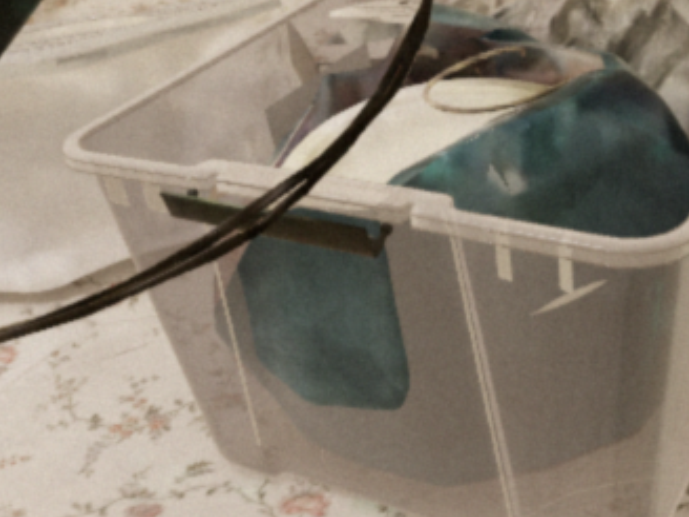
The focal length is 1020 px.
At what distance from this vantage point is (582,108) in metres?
0.579

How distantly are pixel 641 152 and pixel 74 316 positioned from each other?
34.0 cm

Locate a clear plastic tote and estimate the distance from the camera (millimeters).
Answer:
[532,436], 541 millimeters

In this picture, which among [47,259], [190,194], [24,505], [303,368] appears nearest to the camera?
[190,194]

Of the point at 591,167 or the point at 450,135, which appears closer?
the point at 591,167

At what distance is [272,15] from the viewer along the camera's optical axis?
3.781ft

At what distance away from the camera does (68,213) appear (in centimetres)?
92.9

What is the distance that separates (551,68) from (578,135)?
200 millimetres

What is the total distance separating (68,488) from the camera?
736mm

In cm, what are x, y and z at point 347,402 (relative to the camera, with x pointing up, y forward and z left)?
(-9.0, 63.5, -0.2)

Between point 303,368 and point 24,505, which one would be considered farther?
point 24,505

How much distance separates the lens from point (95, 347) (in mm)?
884

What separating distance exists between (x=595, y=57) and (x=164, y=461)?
1.377ft

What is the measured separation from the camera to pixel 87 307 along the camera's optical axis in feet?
1.415

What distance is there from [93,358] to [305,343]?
315mm

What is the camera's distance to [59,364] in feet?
2.854

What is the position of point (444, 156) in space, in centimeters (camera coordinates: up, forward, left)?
(5.4, 54.7, -5.3)

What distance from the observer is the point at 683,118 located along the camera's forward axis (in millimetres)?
719
